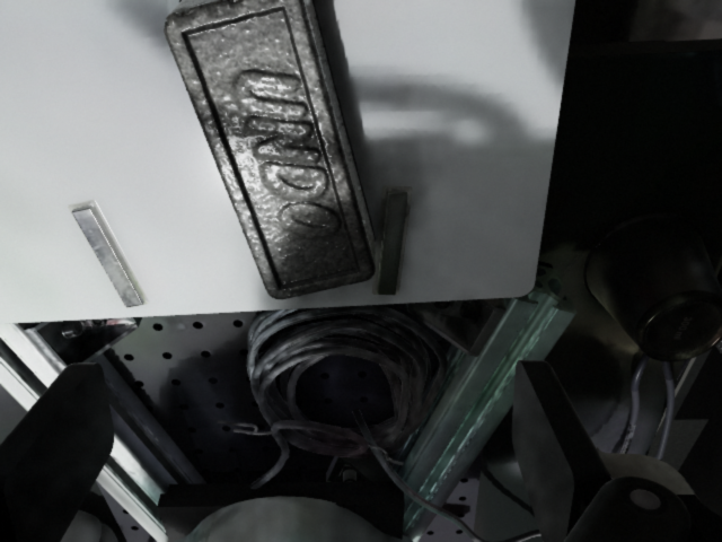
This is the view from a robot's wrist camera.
Seen from the camera, which is farther off, the dark grey block at pixel (279, 191) or the cord at pixel (634, 382)?
the cord
I need to know: is the spot at (214, 385) over 0.24 metres from the camera? Return a boolean.
true
So how much further back is the spot at (247, 407) than the dark cup at pixel (626, 263), then, in m? Roughly is fine.
approximately 0.09 metres
